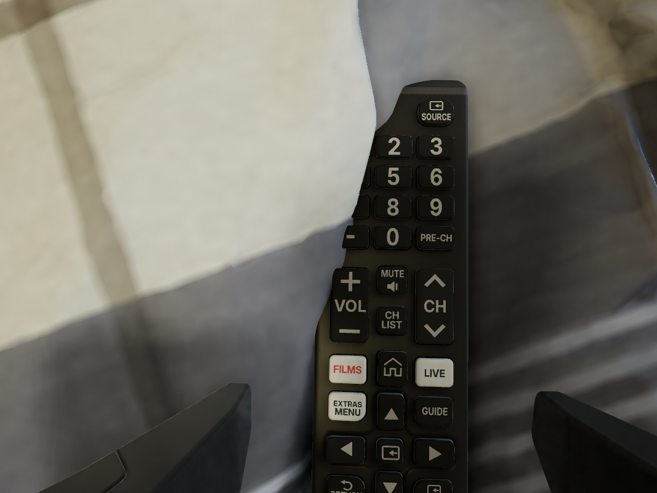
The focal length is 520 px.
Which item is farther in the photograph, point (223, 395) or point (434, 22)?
point (434, 22)

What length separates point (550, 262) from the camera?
0.15m

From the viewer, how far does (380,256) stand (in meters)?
0.15

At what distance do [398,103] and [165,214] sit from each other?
0.236 ft

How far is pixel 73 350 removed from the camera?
0.428ft

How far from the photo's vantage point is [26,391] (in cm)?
12.8

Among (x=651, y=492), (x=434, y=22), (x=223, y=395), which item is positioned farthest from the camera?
(x=434, y=22)

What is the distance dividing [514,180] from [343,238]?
0.06m

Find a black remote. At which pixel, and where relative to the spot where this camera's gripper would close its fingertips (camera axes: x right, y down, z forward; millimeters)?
[382,389], offset (2, 6, 39)

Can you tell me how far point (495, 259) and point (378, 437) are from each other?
62 millimetres

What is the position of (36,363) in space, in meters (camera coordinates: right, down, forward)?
(-0.072, 0.029, 0.128)

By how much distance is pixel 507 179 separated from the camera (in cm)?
15.7

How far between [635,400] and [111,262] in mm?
141

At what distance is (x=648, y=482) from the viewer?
70 mm

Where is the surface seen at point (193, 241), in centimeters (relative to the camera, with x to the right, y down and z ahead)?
(-3.5, -0.1, 13.4)

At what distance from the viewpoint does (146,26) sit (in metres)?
0.13

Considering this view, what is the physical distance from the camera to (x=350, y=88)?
0.452 ft

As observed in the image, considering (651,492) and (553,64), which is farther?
(553,64)
